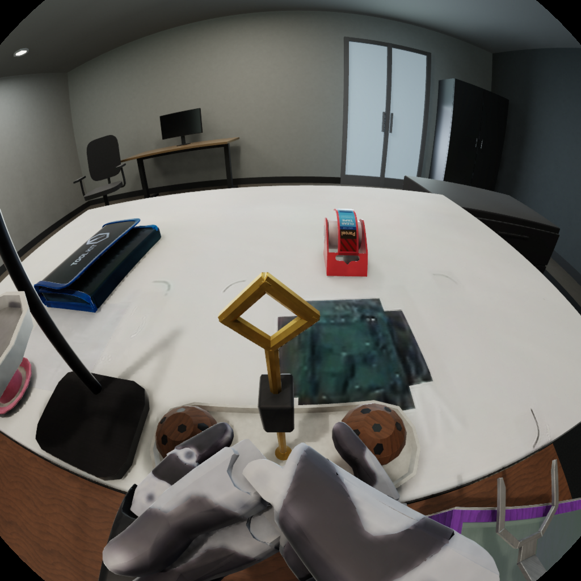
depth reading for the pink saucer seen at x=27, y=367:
0.201m
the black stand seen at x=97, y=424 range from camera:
0.166m
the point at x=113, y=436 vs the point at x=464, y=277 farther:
The point at x=464, y=277
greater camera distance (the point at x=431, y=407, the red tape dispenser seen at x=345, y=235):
The red tape dispenser seen at x=345, y=235
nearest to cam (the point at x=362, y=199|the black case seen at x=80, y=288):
The black case seen at x=80, y=288
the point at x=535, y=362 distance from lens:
0.213m
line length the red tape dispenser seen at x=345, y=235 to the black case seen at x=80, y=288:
0.394m
